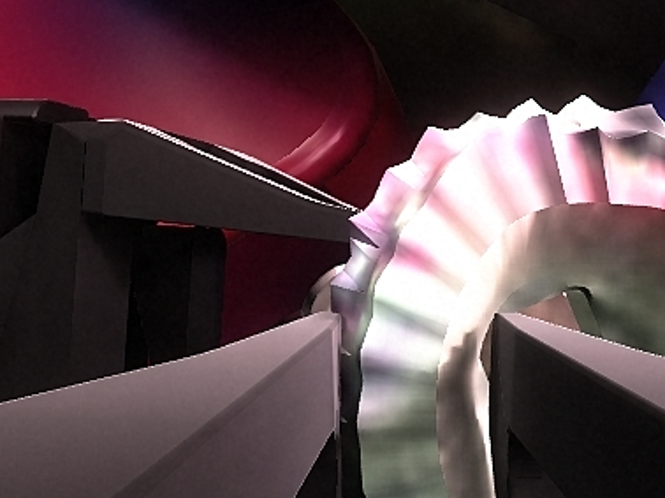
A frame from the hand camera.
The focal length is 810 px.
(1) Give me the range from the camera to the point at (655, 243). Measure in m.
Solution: 0.085 meters.
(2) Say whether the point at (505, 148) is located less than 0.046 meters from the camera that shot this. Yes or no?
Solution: No.
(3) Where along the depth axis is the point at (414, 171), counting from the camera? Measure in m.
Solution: 0.085 meters.
